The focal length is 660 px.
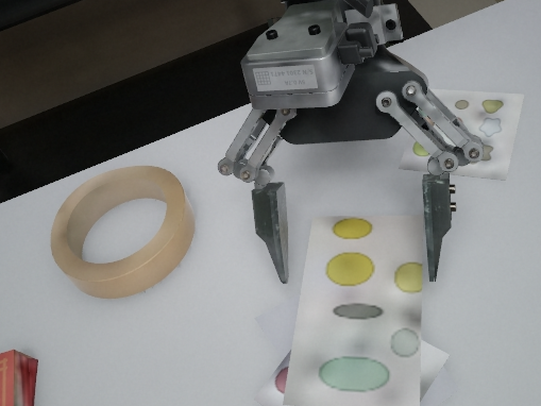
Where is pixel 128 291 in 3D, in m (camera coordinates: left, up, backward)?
(0.094, -0.059, -0.434)

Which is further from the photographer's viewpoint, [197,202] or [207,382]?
[197,202]

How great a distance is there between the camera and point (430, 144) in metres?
0.329

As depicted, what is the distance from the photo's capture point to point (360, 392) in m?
0.347

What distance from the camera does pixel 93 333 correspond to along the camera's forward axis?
16.86 inches

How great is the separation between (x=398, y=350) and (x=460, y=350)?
0.034 metres

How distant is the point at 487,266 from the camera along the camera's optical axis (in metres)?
0.387

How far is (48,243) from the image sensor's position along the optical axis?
19.32 inches

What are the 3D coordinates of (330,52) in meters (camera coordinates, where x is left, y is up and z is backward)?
(-0.025, 0.062, -0.272)

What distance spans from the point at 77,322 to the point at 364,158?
22.7cm

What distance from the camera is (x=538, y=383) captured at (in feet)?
1.106

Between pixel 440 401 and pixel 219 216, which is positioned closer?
pixel 440 401

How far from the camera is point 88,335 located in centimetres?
42.8

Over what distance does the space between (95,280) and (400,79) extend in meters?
0.230

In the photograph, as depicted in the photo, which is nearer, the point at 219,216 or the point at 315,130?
the point at 315,130

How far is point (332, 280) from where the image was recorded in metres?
0.400

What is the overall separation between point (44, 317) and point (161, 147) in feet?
0.530
